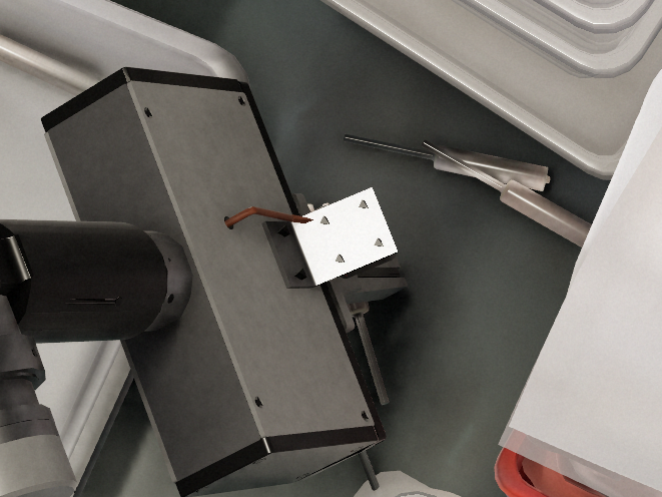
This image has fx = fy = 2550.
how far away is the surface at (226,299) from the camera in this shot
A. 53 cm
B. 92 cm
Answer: B. 92 cm
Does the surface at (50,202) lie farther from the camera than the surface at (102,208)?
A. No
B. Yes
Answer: B. Yes
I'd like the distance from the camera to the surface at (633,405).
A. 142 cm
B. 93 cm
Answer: B. 93 cm
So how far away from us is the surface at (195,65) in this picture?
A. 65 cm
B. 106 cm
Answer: B. 106 cm
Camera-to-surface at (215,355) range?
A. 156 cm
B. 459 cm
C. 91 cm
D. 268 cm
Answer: C. 91 cm
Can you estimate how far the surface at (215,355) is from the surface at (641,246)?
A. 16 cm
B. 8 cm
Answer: A. 16 cm
